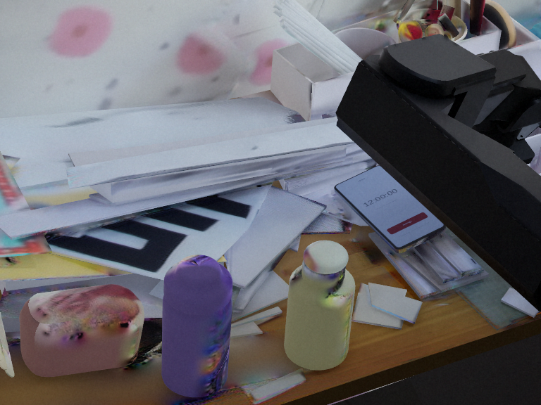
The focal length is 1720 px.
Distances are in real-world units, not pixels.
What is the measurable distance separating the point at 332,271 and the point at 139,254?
0.918 ft

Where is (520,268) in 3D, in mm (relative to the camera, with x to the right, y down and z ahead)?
(230, 61, 1582)

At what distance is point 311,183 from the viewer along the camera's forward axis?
228.1cm

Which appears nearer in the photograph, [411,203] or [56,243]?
[56,243]

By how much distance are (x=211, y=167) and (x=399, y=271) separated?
10.53 inches

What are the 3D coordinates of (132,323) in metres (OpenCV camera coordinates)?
(-0.156, 0.137, 1.940)

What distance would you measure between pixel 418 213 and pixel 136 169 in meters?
0.367

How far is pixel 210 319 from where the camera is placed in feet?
6.152

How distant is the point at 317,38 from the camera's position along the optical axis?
7.667ft

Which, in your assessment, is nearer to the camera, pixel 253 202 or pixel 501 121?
pixel 501 121

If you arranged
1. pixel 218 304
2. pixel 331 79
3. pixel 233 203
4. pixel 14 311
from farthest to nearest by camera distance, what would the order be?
pixel 331 79 > pixel 233 203 > pixel 14 311 > pixel 218 304

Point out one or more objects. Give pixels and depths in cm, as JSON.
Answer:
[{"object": "long white slab", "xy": [297, 143], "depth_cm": 222.0}, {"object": "cream jar", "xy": [327, 319], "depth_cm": 194.0}, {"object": "small white foam scrap", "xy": [381, 298], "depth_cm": 209.5}, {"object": "purple container", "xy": [189, 366], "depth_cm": 191.2}]

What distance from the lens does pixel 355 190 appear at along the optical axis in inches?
88.62

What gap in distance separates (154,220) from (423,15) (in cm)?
59.7

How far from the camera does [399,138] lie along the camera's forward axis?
1703 mm

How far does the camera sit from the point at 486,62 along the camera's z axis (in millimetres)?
1843

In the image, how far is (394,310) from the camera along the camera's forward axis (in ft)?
6.817

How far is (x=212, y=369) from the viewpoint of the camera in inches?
75.64
